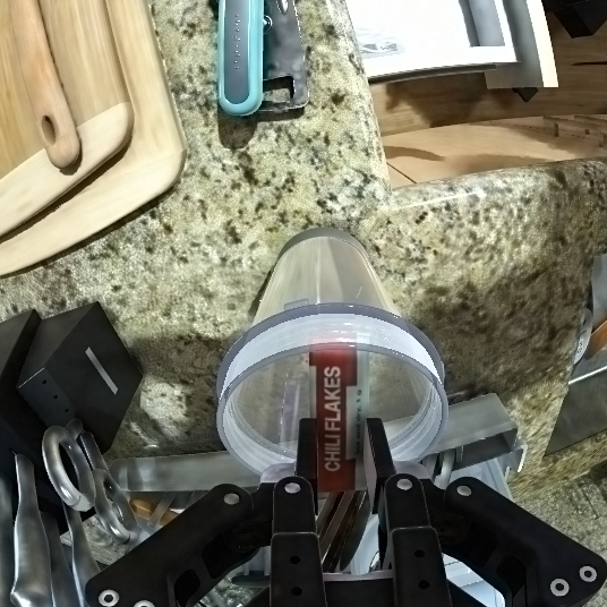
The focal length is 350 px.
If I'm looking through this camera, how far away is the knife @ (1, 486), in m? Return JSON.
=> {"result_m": 0.149}
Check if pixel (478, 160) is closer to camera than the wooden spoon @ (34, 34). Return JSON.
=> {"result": false}
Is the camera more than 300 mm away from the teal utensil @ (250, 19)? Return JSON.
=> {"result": false}
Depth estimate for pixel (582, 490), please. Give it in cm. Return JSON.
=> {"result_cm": 46.2}
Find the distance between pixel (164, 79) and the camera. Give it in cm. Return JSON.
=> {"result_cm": 19.0}
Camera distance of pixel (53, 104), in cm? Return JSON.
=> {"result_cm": 16.0}
